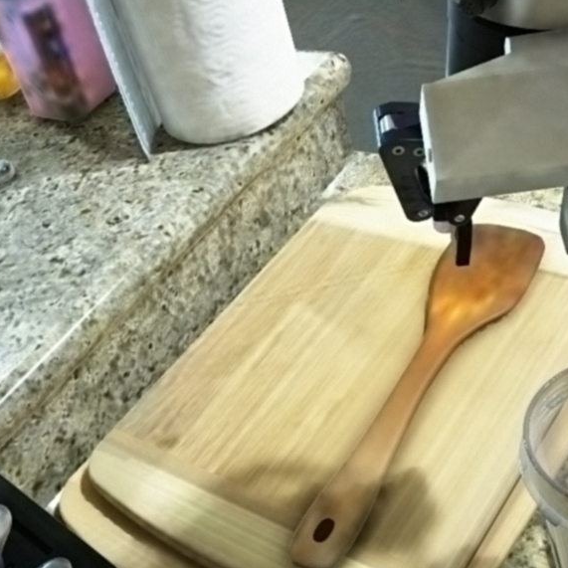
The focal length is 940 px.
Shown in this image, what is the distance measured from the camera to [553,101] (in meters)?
0.314

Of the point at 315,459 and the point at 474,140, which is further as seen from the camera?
the point at 315,459

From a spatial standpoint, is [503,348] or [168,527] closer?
[168,527]

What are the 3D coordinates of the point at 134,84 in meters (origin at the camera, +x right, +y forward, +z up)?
(-0.133, 0.837, 0.178)

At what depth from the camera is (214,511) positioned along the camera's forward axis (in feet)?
2.066

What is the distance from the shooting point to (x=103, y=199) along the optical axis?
813 millimetres

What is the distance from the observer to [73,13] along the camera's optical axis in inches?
35.54

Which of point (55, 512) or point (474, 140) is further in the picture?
point (55, 512)

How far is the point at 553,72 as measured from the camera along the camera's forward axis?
1.037ft

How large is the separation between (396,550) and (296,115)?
1.417 ft

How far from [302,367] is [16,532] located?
302mm

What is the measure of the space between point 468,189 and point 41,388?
43.6cm

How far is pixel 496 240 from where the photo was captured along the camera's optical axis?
0.755 meters

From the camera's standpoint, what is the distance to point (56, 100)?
0.928 m

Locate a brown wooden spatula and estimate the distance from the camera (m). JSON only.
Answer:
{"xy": [494, 261], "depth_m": 0.740}

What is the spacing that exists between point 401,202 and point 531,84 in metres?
0.141

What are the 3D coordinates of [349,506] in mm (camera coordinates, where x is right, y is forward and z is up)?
(41, 595, -140)

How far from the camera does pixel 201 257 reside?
0.808m
